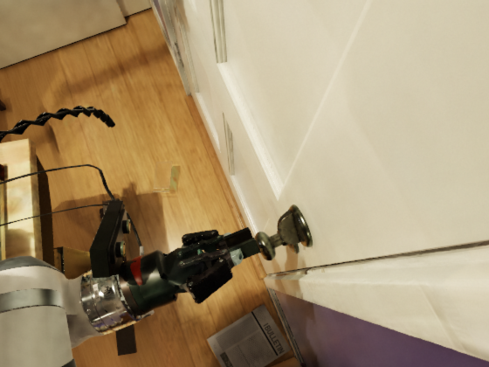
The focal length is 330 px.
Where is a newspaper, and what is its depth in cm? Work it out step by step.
Position in the image: (264, 342)
Opposite edges: (219, 362), (277, 327)
Apparent size = √((277 − 219)² + (362 − 327)²) = 68 px
Actual size ≈ 28.2 cm
Distance from the camera = focal length × actual size ÷ apparent size = 330 × 28.2 ÷ 68 = 136.9 cm
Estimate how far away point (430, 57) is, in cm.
13.7
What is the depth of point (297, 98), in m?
0.345
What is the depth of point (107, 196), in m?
1.550
